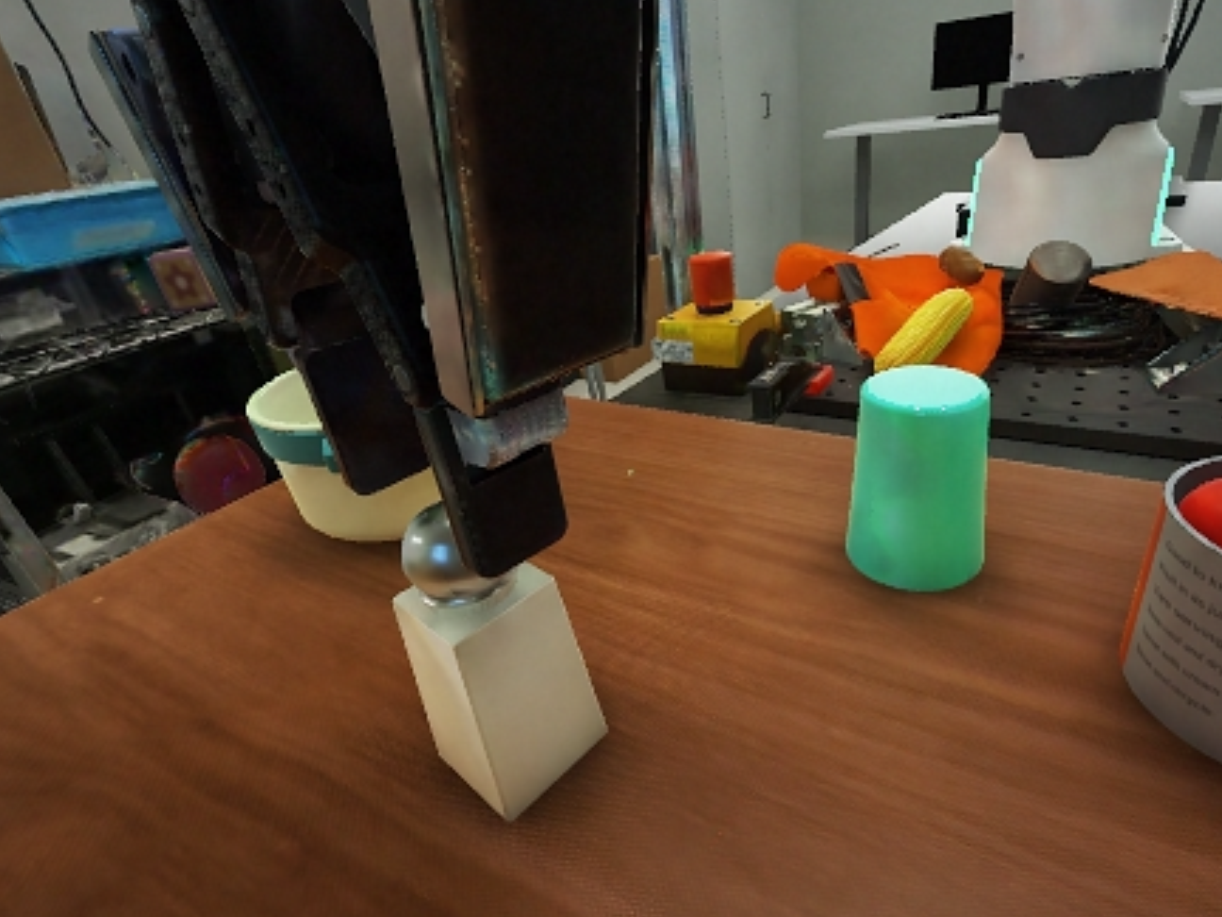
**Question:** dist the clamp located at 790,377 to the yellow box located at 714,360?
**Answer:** 8.5 cm

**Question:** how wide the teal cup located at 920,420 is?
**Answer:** 4.2 cm

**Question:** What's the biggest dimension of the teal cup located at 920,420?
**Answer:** 7.7 cm

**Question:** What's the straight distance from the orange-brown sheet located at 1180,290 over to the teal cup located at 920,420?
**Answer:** 38.4 cm

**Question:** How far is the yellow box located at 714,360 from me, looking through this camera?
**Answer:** 51.3 cm

